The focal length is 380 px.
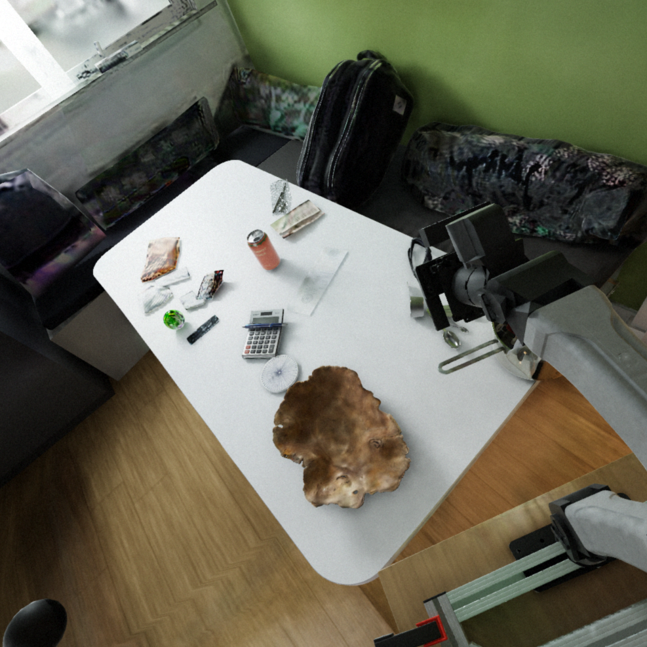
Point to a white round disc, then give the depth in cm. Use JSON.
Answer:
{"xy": [284, 375], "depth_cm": 96.4}

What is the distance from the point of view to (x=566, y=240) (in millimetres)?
1159

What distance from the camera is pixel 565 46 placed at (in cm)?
101.2

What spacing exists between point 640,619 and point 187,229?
5.140 ft

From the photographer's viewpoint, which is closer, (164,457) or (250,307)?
(250,307)

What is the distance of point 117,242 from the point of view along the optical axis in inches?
79.61

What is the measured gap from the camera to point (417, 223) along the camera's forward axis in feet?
4.687

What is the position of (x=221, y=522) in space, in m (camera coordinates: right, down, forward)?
(-0.412, 0.805, 1.564)

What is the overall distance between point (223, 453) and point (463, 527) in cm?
102.9

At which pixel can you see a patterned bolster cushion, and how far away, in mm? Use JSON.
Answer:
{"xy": [462, 167], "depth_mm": 1288}

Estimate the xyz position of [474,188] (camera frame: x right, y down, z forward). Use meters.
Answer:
(0.511, -0.458, 1.297)

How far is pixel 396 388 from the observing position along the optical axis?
2.829 feet

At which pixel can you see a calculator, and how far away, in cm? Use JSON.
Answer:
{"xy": [257, 339], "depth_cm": 104.5}

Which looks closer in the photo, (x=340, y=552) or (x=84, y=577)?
(x=340, y=552)

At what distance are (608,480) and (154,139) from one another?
7.478 feet

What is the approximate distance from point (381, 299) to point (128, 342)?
167.0 centimetres

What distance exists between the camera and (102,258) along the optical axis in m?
1.565

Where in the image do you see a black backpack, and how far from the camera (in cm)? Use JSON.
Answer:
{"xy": [363, 114], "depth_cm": 137.0}

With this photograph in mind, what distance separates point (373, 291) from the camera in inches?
40.85

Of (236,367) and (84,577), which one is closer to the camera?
(236,367)

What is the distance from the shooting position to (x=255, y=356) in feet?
3.352
